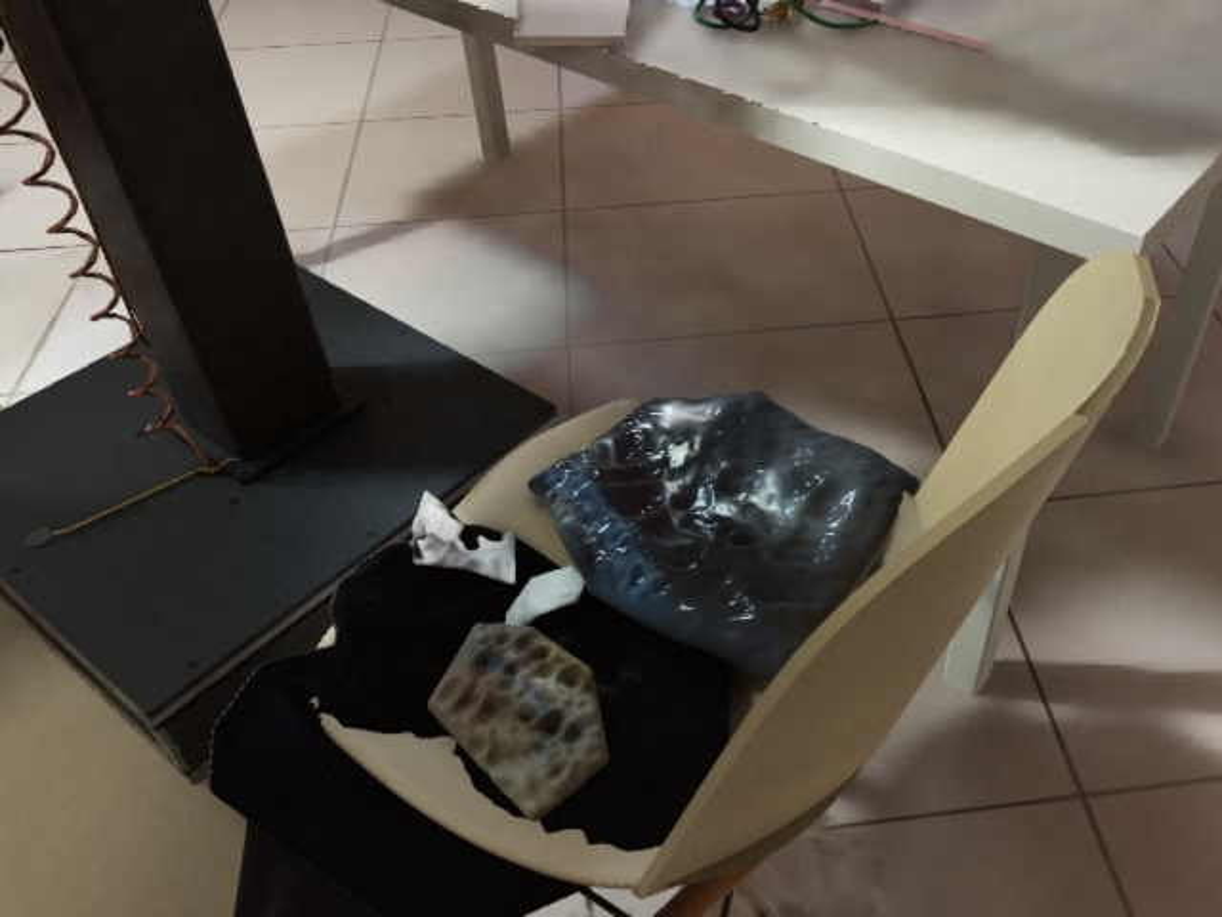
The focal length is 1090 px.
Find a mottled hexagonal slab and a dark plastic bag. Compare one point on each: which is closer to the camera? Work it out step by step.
Mottled hexagonal slab: pixel (520, 686), depth: about 79.0 cm
Dark plastic bag: pixel (776, 526), depth: about 90.8 cm
Compare the depths: 79.0 < 90.8
Closer to the camera: mottled hexagonal slab
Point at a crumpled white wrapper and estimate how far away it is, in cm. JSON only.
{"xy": [434, 512], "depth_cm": 93.4}
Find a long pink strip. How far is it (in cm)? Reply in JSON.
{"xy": [852, 12], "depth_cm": 97.7}
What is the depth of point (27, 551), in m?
1.174
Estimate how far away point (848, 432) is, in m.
1.689
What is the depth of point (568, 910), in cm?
114.7
